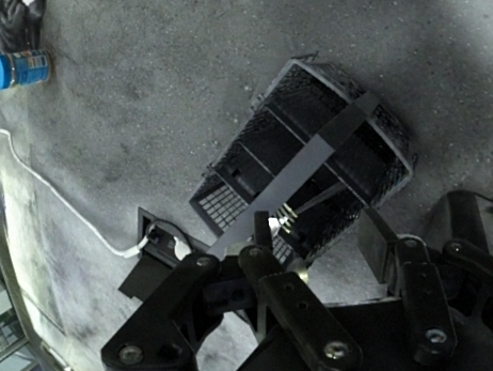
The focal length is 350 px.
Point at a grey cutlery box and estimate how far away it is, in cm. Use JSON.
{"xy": [302, 125], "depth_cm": 34.4}
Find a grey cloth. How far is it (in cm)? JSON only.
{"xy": [11, 13], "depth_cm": 59.7}
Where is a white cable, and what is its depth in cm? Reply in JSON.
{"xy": [50, 185], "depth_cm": 78.6}
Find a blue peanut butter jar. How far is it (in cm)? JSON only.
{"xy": [31, 71], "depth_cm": 60.8}
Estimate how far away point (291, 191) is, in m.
0.232
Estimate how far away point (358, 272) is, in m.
0.468
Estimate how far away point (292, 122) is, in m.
0.346
